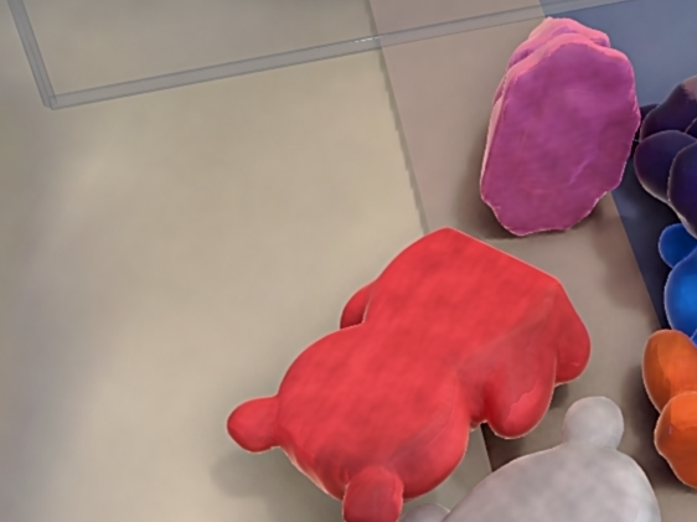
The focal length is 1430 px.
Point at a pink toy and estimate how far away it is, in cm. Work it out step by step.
Location: (550, 149)
Edge pixels: (525, 234), (593, 29)
Size in pixels = √((593 − 525)² + (234 − 29)²) = 216 px
Actual size ≈ 3.7 cm
Depth = focal length × actual size ÷ size in pixels = 1430 × 3.7 ÷ 216 = 24.5 cm
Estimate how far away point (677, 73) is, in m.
0.28
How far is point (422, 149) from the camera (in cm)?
27.4
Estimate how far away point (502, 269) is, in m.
0.23
